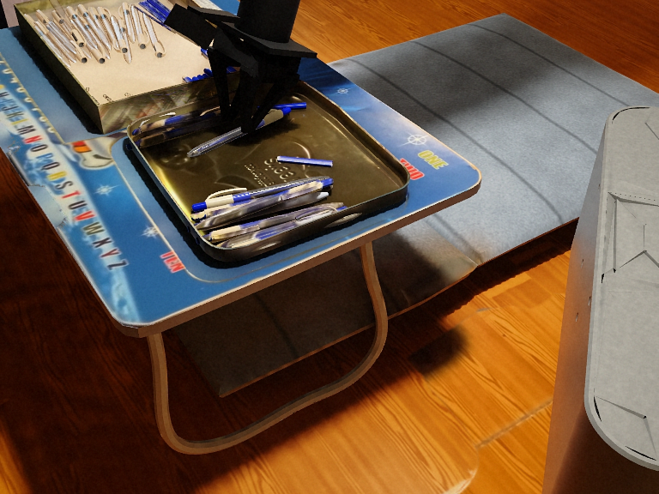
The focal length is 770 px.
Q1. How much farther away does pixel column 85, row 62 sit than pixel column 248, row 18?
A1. The extra depth of pixel column 85, row 62 over pixel column 248, row 18 is 20.4 centimeters.

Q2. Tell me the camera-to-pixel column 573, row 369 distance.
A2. In camera coordinates, pixel column 573, row 369 has a depth of 65.8 centimeters.

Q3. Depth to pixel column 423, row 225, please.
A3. The distance from the camera to pixel column 423, row 225 is 101.1 centimeters.

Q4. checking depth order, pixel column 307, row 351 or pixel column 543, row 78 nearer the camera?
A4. In the depth comparison of pixel column 307, row 351 and pixel column 543, row 78, the closer one is pixel column 307, row 351.

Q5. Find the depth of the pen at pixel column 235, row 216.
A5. The z-distance from the camera to the pen at pixel column 235, row 216 is 69.6 centimeters.

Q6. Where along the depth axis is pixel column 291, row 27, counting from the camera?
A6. The camera sees pixel column 291, row 27 at a depth of 76.4 centimeters.

